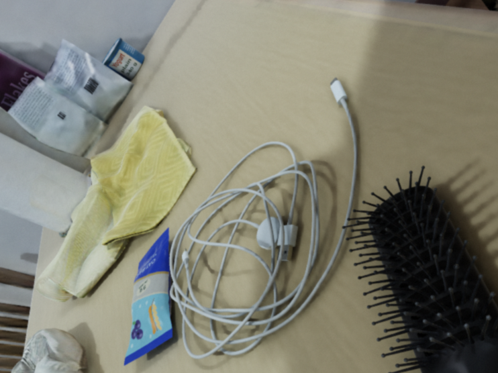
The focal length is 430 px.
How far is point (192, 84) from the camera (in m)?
0.722
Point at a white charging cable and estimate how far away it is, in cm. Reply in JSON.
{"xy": [290, 241], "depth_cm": 33.8}
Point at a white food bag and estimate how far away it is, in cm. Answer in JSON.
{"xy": [74, 134], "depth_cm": 108.2}
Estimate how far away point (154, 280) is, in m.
0.456
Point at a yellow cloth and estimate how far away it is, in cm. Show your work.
Location: (137, 176)
Endpoints: (47, 266), (180, 138)
Apparent span = sqrt((180 - 47)^2 + (266 - 138)^2) = 185 px
Physical span: about 29.0 cm
Distance = focal length * physical span / apparent span = 430 * 29.0 / 185 = 67.4 cm
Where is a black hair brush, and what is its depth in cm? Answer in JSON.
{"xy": [457, 348], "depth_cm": 19.4}
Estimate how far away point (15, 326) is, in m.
1.111
